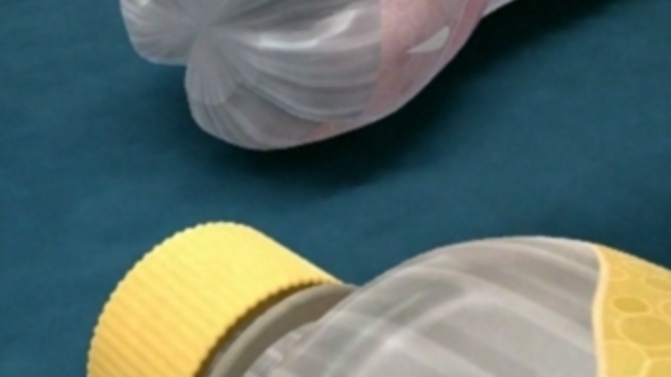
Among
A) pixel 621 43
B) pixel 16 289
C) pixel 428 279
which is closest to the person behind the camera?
pixel 428 279

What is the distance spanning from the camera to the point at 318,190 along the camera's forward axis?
0.248 meters

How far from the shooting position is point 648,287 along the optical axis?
0.109 metres

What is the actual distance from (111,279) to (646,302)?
136 mm

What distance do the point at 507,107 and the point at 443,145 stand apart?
22 mm

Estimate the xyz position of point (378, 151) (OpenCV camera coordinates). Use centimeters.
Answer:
(0.9, -0.8, 26.1)

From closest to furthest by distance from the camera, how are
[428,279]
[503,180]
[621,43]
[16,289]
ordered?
1. [428,279]
2. [16,289]
3. [503,180]
4. [621,43]

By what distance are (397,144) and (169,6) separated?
0.057 meters

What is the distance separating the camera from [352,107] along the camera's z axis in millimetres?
237

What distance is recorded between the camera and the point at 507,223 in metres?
0.236

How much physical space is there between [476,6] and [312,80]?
0.152ft

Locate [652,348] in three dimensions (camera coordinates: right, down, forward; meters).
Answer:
(0.025, 0.013, 0.099)

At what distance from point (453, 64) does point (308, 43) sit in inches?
2.95

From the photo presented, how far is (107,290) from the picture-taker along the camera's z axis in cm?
22.1

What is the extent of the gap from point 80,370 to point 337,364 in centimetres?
10.6

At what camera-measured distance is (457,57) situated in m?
0.298

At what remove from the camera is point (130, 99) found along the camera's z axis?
0.933 feet

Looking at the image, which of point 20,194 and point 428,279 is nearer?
point 428,279

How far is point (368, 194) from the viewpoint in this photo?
0.808 ft

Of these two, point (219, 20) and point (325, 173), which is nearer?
point (219, 20)

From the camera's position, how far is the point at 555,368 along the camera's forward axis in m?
0.098

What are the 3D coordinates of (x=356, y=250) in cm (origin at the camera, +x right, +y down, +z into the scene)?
(0.4, 1.1, 23.0)

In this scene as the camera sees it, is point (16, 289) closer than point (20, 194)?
Yes
